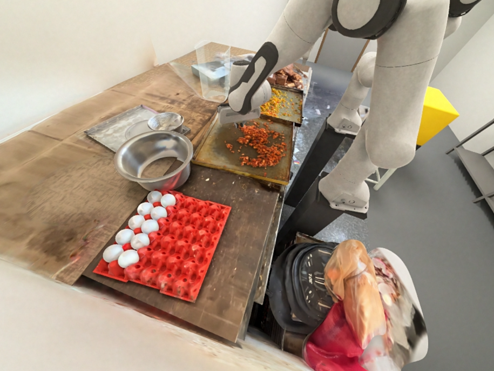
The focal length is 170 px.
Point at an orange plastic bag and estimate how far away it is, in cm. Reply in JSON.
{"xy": [344, 262], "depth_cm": 72.6}
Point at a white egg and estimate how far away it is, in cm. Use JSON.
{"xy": [128, 260], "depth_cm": 44.9}
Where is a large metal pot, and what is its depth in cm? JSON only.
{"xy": [132, 166], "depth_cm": 62.5}
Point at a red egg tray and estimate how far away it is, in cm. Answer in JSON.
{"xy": [160, 269], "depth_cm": 49.1}
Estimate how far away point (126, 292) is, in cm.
45.5
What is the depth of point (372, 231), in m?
1.816
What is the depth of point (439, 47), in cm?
32.8
